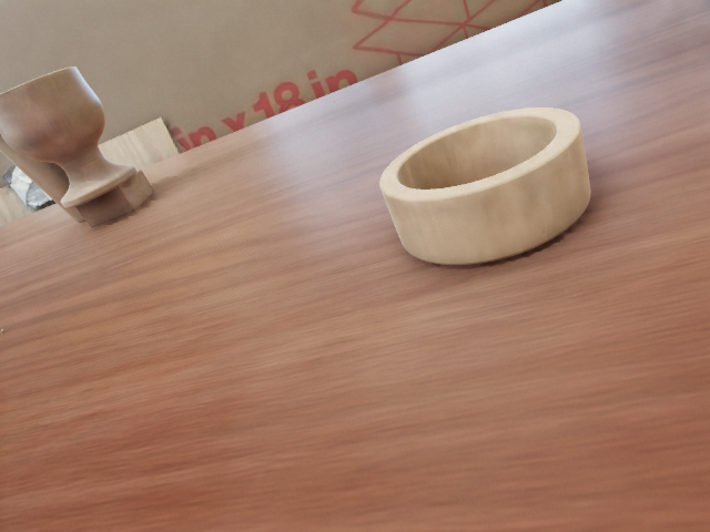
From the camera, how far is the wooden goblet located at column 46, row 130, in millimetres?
217 mm.
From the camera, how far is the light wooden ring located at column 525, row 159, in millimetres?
108 mm.
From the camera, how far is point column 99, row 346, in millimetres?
124 mm.
